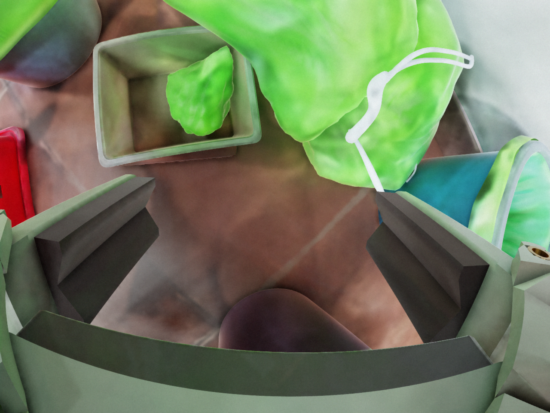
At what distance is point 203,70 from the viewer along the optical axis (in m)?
0.319

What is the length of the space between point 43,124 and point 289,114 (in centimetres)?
40.9

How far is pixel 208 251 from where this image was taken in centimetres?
44.3

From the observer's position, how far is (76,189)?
370 mm

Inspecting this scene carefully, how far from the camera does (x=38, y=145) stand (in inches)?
13.37

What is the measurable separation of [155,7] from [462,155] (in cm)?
57.0

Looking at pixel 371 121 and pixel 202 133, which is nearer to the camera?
pixel 371 121

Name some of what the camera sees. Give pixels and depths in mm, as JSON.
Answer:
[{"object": "tied bag", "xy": [345, 39], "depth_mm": 212}]

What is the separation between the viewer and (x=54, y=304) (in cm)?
4.4

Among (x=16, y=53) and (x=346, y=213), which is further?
(x=346, y=213)

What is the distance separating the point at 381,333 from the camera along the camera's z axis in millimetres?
574

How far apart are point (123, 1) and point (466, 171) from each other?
0.616m

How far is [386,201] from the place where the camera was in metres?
0.080

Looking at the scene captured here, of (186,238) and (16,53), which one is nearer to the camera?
(16,53)

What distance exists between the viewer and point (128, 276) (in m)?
0.412

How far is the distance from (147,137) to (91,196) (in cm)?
36.7

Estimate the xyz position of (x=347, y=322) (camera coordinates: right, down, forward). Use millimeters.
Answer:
(155, 247, 540)

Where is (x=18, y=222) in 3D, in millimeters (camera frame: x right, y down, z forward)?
(-420, 26, 316)
